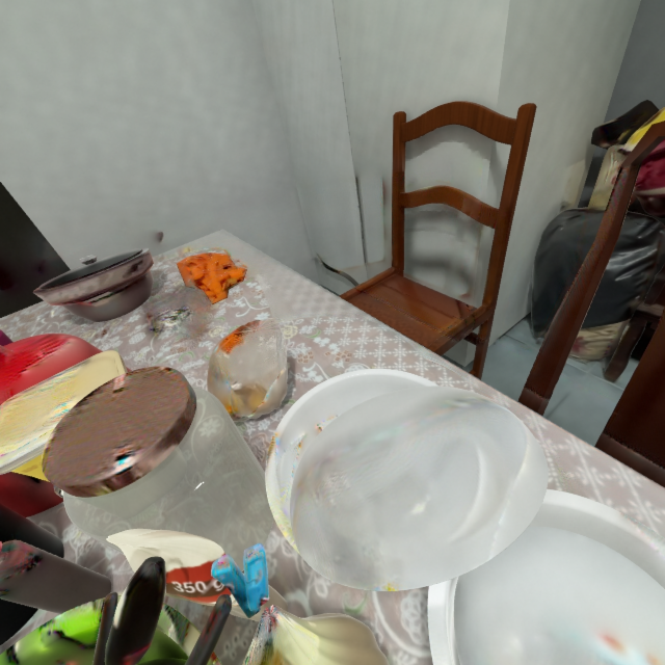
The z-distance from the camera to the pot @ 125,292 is 752 millimetres.
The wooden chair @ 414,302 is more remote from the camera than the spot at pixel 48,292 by 453 millimetres.
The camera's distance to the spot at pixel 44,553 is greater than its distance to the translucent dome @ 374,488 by 68 millimetres.
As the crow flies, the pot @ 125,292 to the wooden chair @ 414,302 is 871 millimetres.
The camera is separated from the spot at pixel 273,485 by 303 millimetres.
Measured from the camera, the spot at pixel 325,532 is 210 millimetres away.
